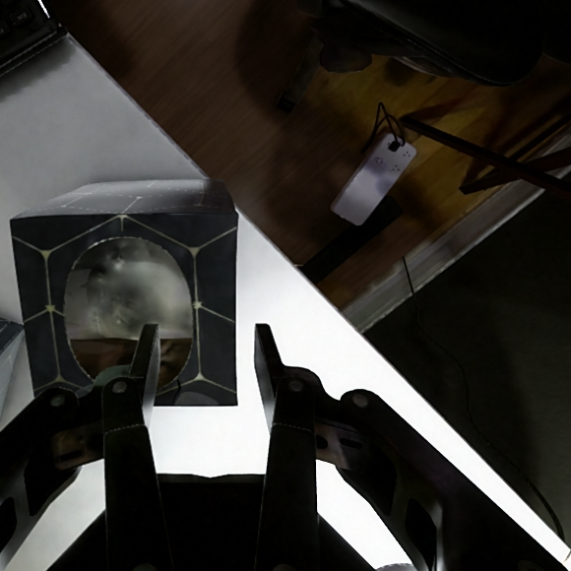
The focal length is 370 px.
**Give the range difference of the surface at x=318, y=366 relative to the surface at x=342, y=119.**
-61.2 cm.

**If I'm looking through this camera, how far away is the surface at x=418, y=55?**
48.8 cm.

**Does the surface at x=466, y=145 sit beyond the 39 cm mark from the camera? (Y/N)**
Y.

